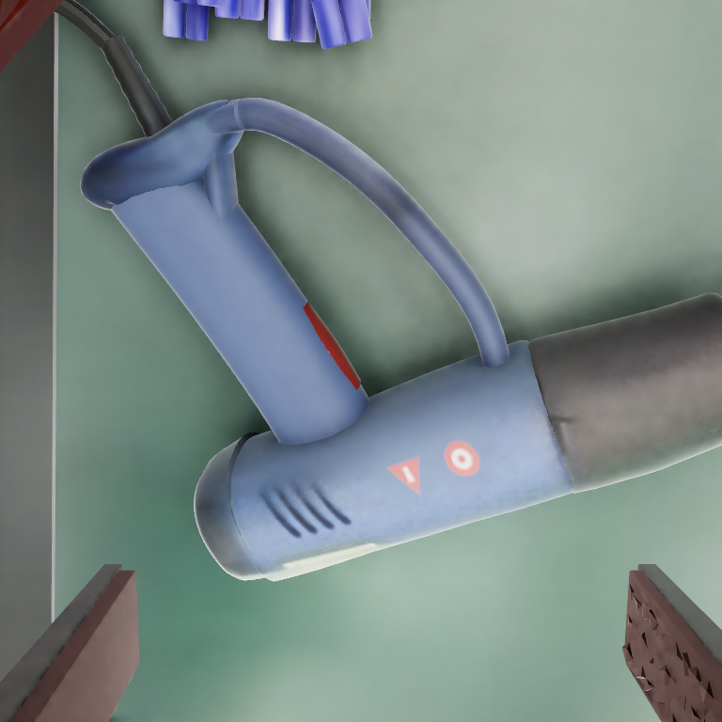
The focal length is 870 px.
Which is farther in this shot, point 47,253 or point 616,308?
point 47,253

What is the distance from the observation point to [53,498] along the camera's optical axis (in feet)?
1.353

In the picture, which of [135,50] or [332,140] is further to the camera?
[135,50]

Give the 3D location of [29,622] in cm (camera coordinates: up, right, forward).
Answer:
(-42.6, -53.9, 141.0)

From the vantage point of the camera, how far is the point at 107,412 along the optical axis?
0.392m

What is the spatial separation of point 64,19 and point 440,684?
35.2cm

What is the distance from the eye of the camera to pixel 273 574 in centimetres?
33.9

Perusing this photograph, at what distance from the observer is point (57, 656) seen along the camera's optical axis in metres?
0.132

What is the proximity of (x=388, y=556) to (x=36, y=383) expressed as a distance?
3.123ft

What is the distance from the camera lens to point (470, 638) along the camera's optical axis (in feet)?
1.413

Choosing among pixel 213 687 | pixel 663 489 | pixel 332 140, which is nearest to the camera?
pixel 332 140

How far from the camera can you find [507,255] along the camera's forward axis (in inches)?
13.88

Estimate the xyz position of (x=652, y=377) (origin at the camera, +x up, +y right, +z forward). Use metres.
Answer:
(-0.006, 0.100, 0.297)

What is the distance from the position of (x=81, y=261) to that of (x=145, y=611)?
0.599 ft

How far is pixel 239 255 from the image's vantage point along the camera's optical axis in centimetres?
32.2

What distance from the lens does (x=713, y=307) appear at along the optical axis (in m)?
0.303

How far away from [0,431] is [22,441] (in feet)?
0.112
